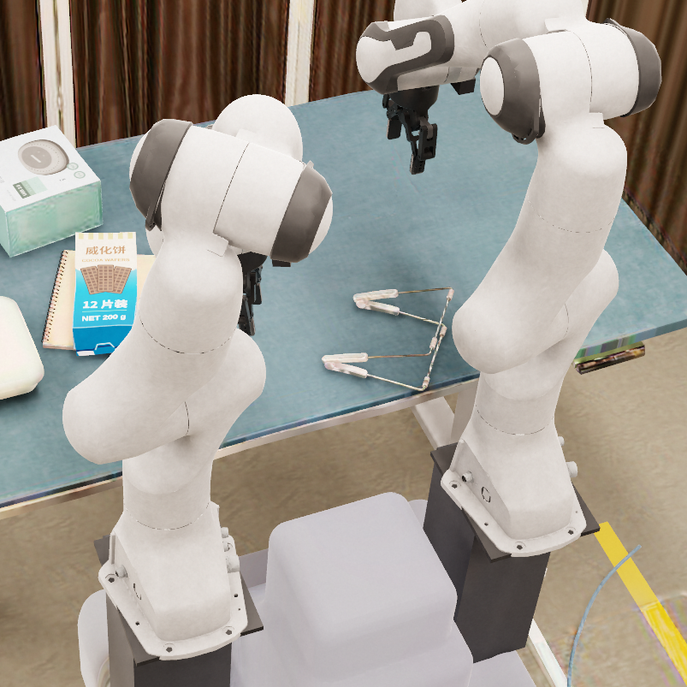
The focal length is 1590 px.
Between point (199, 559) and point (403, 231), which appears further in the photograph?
point (403, 231)

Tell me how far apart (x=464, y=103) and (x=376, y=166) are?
256mm

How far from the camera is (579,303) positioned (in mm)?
2034

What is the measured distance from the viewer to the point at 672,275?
2.62 m

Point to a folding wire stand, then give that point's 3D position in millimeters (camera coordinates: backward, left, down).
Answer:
(335, 364), at (-2413, 12, 31)

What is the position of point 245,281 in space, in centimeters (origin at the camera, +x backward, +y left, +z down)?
(-222.8, 13.7, -8.7)

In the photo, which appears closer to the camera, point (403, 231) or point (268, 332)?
point (268, 332)

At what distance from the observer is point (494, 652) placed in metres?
2.53

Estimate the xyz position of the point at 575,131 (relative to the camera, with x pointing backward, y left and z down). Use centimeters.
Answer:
(-183.7, -26.9, -24.6)

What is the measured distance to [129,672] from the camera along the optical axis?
2214 mm

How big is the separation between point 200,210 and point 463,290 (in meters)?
0.98

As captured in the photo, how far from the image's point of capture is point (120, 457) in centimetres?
185.8

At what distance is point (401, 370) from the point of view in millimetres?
2426

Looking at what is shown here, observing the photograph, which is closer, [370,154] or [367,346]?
[367,346]

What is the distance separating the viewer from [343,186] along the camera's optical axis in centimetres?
271.8

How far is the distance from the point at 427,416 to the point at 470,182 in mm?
716

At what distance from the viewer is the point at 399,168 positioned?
2.76 m

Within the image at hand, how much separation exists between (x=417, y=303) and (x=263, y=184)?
0.92 meters
